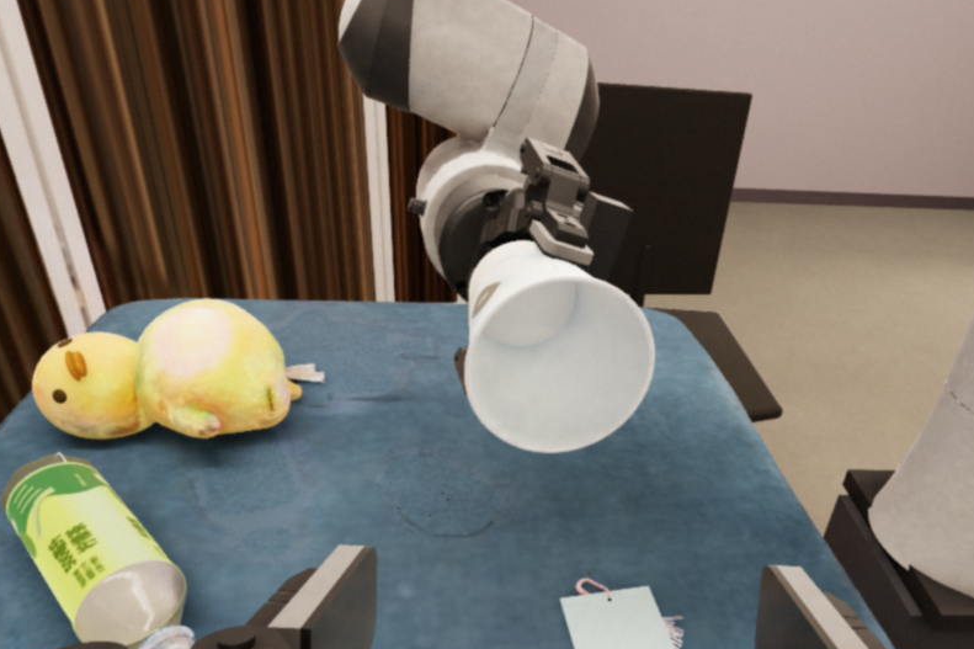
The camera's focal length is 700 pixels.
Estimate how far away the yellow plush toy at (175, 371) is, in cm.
61.1
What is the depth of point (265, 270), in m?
1.287
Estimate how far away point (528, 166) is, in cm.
35.0
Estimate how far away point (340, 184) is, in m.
1.338
